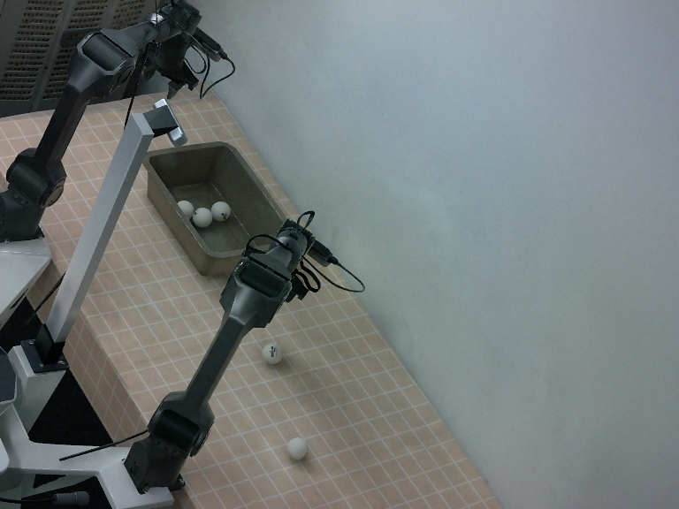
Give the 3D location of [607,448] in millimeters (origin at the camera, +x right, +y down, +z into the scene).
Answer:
(476, 344, 3166)

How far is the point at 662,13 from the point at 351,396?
1000mm

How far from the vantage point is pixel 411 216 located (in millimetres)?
3513

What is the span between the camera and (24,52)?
3.807m

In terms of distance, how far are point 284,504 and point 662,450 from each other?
2.233 ft

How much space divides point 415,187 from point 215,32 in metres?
0.735

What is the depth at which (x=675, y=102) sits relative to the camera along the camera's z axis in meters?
2.934

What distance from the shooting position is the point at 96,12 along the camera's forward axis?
3.829 meters

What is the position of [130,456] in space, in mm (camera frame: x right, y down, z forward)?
(-360, 348, 3074)

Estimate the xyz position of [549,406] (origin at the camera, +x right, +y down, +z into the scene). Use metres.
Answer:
(0.385, 0.280, 3.272)

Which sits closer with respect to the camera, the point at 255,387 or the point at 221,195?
the point at 255,387

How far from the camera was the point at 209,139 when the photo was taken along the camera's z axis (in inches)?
152.22

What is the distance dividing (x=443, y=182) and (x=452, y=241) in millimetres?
115

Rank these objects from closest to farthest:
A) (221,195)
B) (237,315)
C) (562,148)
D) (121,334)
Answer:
(237,315), (562,148), (121,334), (221,195)

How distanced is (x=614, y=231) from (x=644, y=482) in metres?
0.441

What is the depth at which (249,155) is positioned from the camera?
152.65 inches

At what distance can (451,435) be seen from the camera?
3.497 m

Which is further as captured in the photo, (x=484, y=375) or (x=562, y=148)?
(x=484, y=375)

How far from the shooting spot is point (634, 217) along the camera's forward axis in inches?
119.75

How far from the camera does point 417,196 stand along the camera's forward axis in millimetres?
3490

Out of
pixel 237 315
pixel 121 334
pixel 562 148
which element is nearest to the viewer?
pixel 237 315

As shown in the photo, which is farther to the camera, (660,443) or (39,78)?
(39,78)

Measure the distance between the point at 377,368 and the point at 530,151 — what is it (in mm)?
594
